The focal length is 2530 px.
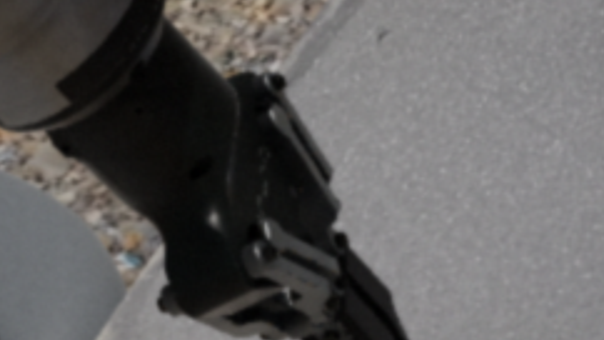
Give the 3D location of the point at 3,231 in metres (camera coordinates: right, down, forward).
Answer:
(-0.236, 0.049, 2.019)

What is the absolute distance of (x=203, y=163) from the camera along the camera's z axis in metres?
0.76

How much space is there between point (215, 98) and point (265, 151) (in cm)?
4.7

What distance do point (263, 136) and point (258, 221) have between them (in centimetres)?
3.9

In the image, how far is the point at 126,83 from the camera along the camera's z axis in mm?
732

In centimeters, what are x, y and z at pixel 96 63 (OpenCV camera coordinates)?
(-5.8, -3.0, 71.7)

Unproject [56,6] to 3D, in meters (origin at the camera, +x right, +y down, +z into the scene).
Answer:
(-0.068, -0.045, 0.701)

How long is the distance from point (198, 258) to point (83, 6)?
93mm

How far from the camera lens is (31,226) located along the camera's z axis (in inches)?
79.74

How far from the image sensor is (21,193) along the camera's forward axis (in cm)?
206.2

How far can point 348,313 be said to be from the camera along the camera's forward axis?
31.78 inches

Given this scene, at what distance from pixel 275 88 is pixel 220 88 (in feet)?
0.16

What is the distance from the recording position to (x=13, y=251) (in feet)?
6.57

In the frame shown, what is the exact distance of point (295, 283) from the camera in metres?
0.77

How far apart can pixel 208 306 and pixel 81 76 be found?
0.286 feet

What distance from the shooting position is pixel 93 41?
2.335 feet

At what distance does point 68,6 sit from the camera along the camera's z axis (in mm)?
705

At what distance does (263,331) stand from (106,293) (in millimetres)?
1207
